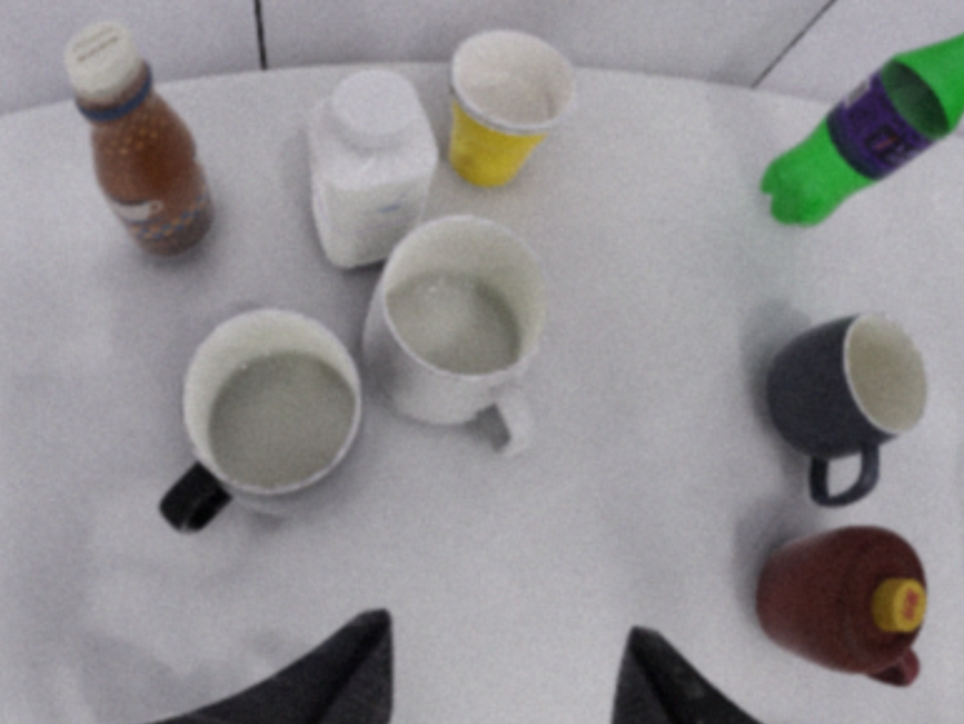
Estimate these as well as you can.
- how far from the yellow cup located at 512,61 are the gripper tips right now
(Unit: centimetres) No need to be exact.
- I'd put it at 36cm.
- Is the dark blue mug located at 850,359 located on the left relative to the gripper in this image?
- Nope
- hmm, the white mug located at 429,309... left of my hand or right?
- I'd say left.
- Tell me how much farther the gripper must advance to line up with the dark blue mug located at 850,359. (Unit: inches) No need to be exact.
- That'd be 13in.
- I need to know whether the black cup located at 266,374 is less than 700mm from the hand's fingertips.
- Yep
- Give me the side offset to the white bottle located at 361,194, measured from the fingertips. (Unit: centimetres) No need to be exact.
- About 8cm left, I think.
